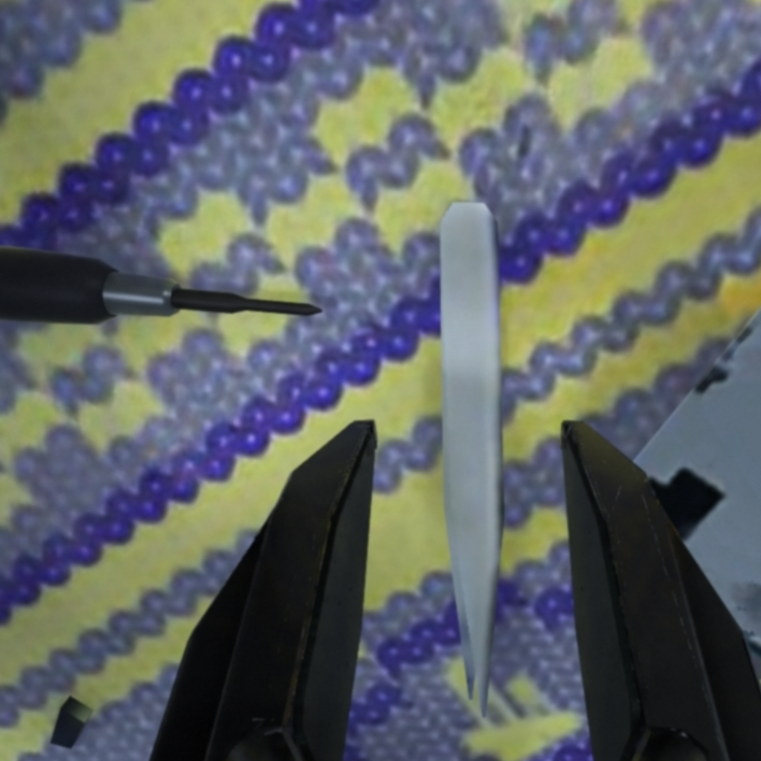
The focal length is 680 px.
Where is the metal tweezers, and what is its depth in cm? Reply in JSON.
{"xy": [473, 328], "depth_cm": 13.2}
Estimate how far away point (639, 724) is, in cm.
6.7
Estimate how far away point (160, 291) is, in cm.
12.4
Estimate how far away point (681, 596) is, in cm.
7.5
